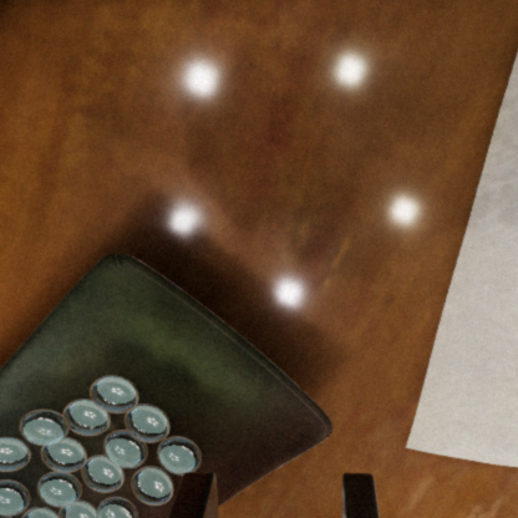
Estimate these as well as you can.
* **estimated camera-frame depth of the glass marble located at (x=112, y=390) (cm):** 22.9
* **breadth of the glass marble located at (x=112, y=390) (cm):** 1.8
